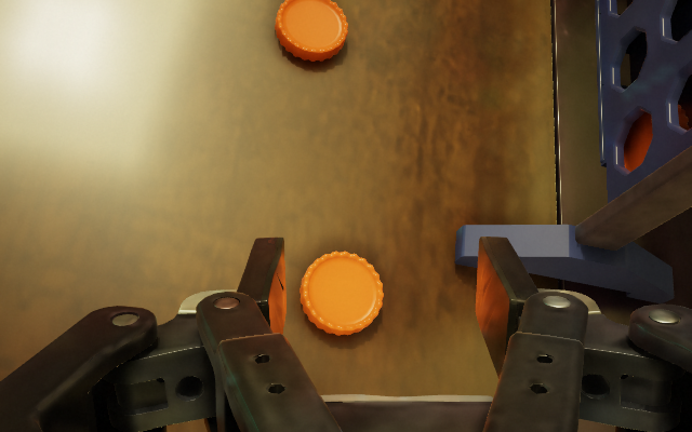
- From the camera, how far is the orange disc near column 336, row 302? A rough figure will do. Reply in plain English.
- Around 11 in.
- Does a 2 in opening suffice to grasp the orange disc near column 336, row 302 across its width?
- Yes
